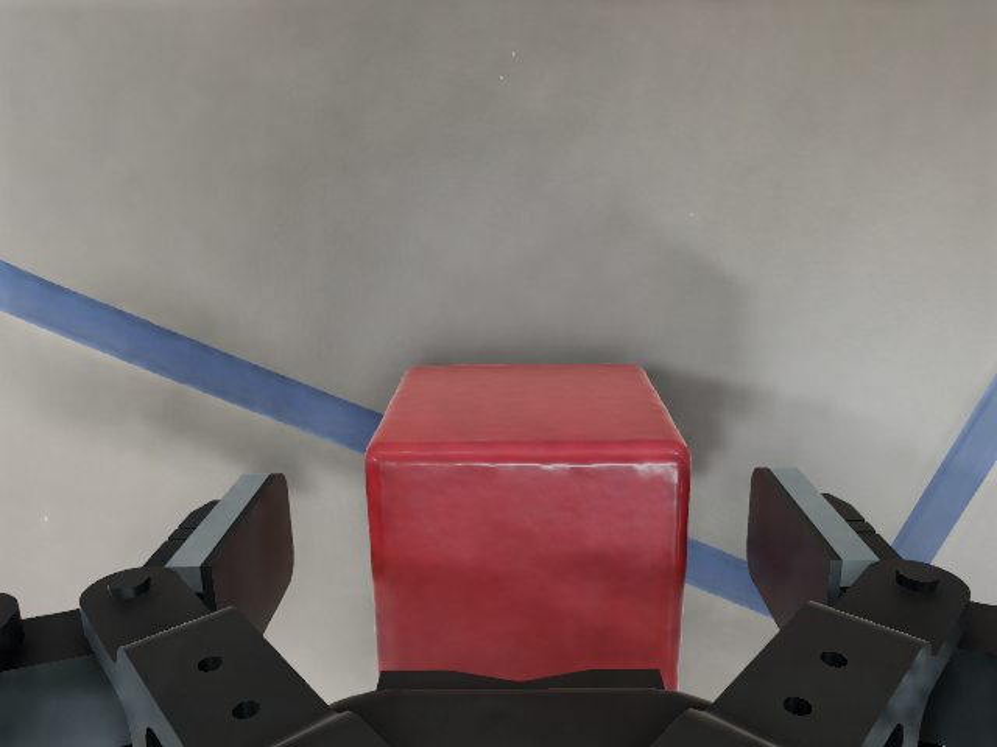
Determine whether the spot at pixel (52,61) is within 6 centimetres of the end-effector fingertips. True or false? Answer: false
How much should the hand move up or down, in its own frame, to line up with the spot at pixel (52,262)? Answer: 4.4 centimetres up
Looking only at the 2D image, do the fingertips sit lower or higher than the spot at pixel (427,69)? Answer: lower
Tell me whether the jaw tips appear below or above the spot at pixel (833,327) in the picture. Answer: below
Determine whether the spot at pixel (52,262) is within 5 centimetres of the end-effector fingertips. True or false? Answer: false
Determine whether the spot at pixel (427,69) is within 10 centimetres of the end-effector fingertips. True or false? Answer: true
